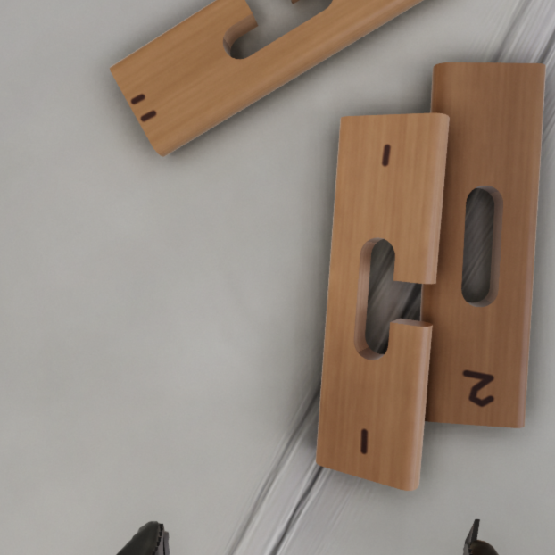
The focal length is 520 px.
**Question:** does the point at [193, 35] sit further than 20 centimeters away from the lens
Reply YES or NO.
**Answer:** NO

**Question:** What is the distance between the camera and the point at [200, 40]? Measure in cm. No need to be exact. Tell me briefly.
**Answer:** The point at [200, 40] has a depth from the camera of 14 centimeters.

**Question:** Say the depth of the point at [390, 168]. Measure in cm. No need to be exact. Tell me briefly.
**Answer:** Seen from the camera, the point at [390, 168] lies at a depth of 13 centimeters.

